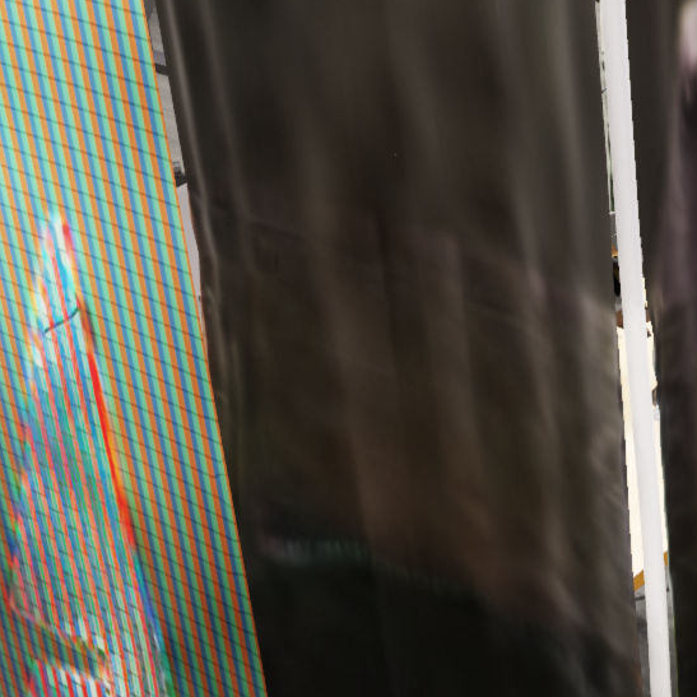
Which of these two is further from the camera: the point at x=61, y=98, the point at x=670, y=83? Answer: The point at x=61, y=98.
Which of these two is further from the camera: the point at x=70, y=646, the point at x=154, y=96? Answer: The point at x=70, y=646.
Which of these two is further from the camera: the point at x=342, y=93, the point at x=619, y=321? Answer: The point at x=619, y=321.
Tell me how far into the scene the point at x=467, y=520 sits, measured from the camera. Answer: Approx. 3.44 metres.
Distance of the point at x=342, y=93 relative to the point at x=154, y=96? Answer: Approx. 0.26 metres.
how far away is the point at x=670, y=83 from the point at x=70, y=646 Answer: Approx. 1.68 metres.
